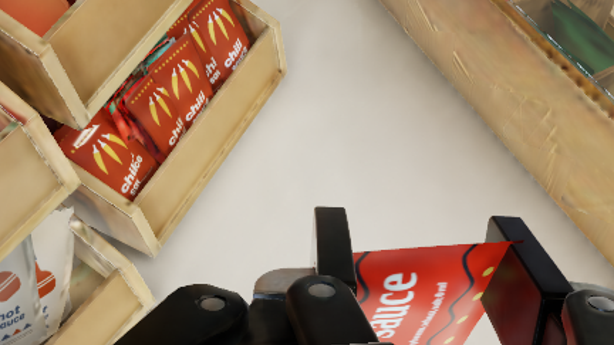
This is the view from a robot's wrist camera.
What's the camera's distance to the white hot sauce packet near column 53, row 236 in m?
0.364
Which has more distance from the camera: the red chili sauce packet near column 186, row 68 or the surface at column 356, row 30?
surface at column 356, row 30
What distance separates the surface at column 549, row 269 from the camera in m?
0.143
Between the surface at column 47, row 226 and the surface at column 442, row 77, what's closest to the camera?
surface at column 47, row 226
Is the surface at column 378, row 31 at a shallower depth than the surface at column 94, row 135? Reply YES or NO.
NO
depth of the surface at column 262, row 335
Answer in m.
0.119
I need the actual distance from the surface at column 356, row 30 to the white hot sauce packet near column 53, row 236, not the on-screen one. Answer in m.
0.271
